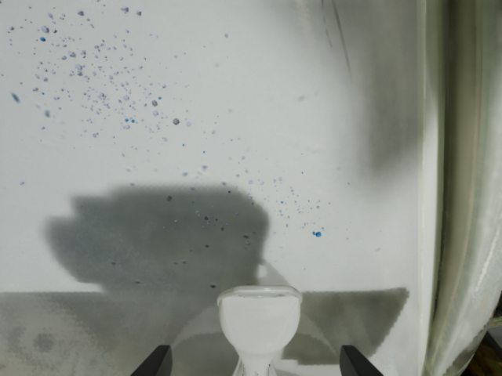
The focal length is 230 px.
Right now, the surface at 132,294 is 6.1 centimeters from the gripper tips.
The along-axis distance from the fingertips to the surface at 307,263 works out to 1.5 centimeters.
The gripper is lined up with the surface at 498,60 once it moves 7.2 centimeters right and 10.2 centimeters up.
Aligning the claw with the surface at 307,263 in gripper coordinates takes 2.1 centimeters right and 2.9 centimeters up.
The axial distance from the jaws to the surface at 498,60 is 0.7 centimeters.
